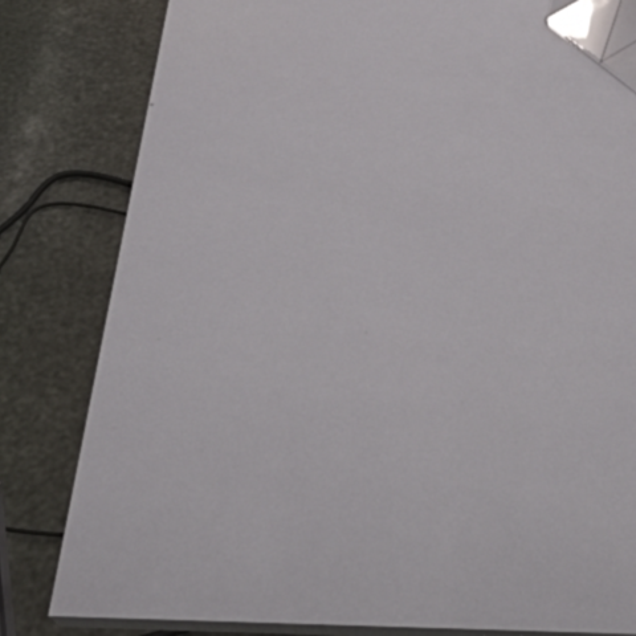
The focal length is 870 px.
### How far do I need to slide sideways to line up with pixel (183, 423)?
left by 6.2 centimetres

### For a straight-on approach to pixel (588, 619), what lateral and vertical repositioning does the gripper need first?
right by 8.6 centimetres; down by 12.2 centimetres

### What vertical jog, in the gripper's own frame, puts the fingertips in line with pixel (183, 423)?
down by 7.0 centimetres

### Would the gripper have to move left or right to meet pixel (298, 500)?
left

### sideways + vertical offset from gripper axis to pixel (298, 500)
left by 1.6 centimetres; down by 9.2 centimetres

